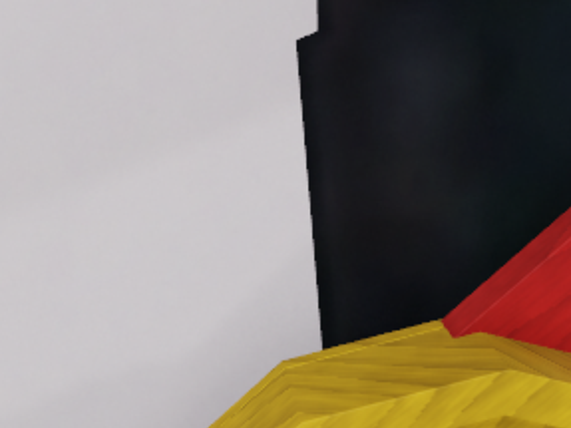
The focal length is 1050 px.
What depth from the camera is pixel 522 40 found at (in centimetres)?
17.8

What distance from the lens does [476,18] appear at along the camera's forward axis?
0.579 ft

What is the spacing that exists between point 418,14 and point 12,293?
8.2 cm

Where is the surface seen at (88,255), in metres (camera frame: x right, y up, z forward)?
(-0.034, -0.007, 0.180)

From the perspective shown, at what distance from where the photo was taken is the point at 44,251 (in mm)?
179

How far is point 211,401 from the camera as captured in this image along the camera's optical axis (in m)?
0.19

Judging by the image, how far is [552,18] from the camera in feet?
0.58

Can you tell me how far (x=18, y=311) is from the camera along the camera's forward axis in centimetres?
18.1

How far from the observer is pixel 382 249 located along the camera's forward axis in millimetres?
183

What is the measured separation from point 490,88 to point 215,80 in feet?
0.15

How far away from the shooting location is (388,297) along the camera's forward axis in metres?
0.18

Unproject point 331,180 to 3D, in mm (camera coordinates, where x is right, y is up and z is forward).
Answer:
(7, 6, 180)

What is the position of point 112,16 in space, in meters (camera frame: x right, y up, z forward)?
(-0.028, 0.032, 0.172)

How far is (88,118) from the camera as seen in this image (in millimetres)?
175

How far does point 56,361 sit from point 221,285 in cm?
3.3
